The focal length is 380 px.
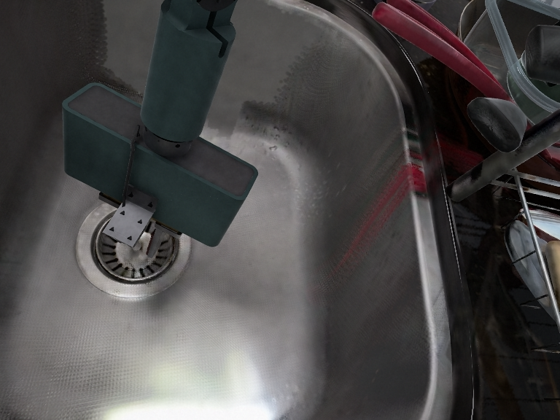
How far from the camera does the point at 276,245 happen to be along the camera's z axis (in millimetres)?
453

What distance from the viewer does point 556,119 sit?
231 millimetres

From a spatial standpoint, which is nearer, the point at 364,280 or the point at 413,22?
the point at 413,22

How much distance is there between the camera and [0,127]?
0.317 metres

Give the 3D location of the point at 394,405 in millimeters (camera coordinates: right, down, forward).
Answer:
(83, 142, 276)

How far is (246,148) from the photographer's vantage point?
496 millimetres

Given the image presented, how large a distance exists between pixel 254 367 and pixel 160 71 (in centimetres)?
29.3

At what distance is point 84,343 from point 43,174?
17.4 centimetres

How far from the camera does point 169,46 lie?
22.7cm

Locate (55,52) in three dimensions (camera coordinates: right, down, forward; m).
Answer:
(-0.219, -0.154, 0.371)

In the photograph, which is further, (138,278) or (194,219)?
(138,278)

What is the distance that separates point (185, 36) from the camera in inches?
8.63

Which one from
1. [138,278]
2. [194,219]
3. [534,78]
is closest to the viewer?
[534,78]

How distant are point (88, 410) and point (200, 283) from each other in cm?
15.1

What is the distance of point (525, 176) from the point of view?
0.274m

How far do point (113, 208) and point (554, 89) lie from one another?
1.519 feet

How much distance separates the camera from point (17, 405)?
30.8 centimetres

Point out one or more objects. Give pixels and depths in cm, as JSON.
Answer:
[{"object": "metal dish rack", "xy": [456, 189], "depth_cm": 30.3}, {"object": "red utensil", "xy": [414, 30], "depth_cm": 23.0}]
